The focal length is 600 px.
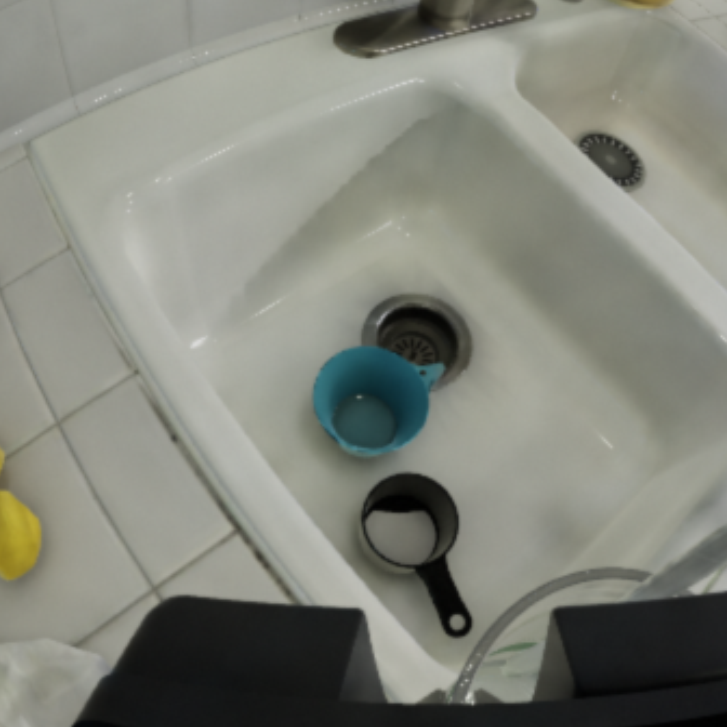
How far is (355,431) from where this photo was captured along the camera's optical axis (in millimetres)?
539

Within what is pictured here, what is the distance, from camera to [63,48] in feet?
1.238

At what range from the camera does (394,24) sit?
19.90 inches

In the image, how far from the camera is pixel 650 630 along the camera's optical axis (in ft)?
0.129

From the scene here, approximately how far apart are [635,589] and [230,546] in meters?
0.212

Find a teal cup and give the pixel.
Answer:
[360,407]

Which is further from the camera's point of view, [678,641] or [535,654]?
[535,654]

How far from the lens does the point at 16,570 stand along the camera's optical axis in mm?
259

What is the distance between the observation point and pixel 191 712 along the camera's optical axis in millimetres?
35

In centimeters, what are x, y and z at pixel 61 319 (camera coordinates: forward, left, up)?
(34.2, 19.1, 2.7)

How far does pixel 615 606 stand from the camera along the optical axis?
0.141 ft

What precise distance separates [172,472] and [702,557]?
0.264m

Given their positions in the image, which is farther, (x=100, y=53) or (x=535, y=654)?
(x=100, y=53)

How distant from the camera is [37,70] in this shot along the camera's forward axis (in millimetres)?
376

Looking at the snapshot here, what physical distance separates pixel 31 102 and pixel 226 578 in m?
0.385

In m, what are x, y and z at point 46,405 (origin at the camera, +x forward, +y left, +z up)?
(0.318, 0.188, -0.024)

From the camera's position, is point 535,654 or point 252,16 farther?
point 252,16

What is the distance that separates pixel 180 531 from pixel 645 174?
726 millimetres
